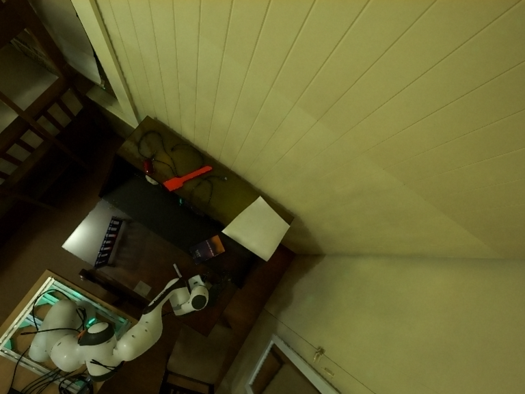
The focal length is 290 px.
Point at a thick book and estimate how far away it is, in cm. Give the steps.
Location: (209, 252)
Edge pixels: (192, 256), (221, 243)
Apparent size = √((221 - 192)² + (256 - 243)²) = 32 px
Real size ≈ 18.4 cm
Distance from the camera = focal length × real size / apparent size = 290 × 18.4 / 32 = 166.8 cm
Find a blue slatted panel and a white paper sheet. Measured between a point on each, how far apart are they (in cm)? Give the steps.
Blue slatted panel: pixel (102, 265), depth ≈ 152.1 cm
White paper sheet: pixel (258, 217), depth ≈ 163.5 cm
Gap in the image plane ≈ 84.9 cm
Depth gap = 163.5 - 152.1 = 11.4 cm
Distance = √(gap in the image plane² + depth gap²) = √(84.9² + 11.4²) = 85.7 cm
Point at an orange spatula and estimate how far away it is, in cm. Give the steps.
Location: (176, 181)
Edge pixels: (166, 187), (211, 167)
Apparent size = √((211 - 166)² + (187 - 167)²) = 49 px
Real size ≈ 26.4 cm
Distance from the camera = focal length × real size / apparent size = 290 × 26.4 / 49 = 156.2 cm
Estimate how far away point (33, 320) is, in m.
1.476
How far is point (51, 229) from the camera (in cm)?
230.0
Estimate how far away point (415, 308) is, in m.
1.120
